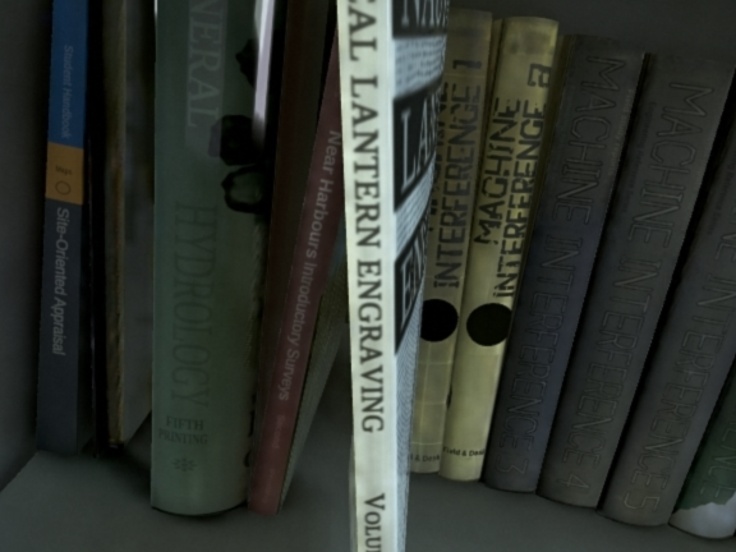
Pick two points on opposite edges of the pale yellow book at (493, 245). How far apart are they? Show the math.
Physical size: about 25.3 cm
Endpoints: (460, 481), (526, 16)
Size in the image = sqrt((526 - 460)^2 + (481 - 16)^2) = 470 px
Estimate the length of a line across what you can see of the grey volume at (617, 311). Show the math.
Physical size: about 25.2 cm
Endpoints: (563, 504), (690, 57)
Size in the image = sqrt((690 - 563)^2 + (504 - 57)^2) = 465 px
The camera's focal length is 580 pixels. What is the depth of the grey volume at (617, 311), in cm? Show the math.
Depth = focal length * physical size / size in the image = 580 * 25.2 / 465 = 31.4 cm
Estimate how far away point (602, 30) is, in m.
0.421
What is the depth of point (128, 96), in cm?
25.4
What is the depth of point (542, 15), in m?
0.420
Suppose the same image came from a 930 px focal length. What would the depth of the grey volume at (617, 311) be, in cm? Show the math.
Depth = focal length * physical size / size in the image = 930 * 25.2 / 465 = 50.4 cm
